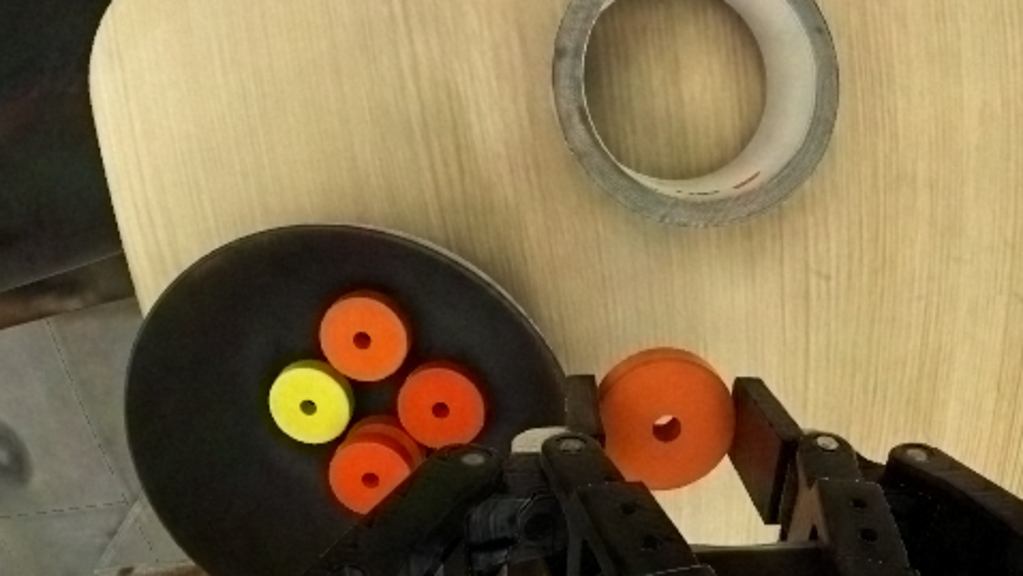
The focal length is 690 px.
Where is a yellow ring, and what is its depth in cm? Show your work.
Pixel: (324, 429)
Edges: (282, 371), (342, 431)
Size in the image = √((342 - 282)² + (431 - 371)²) = 85 px
Real size ≈ 3.6 cm
Distance = focal length · real size / size in the image = 690 · 3.6 / 85 = 29.2 cm
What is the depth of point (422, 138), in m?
0.25
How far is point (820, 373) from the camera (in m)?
0.28
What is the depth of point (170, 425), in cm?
25.5
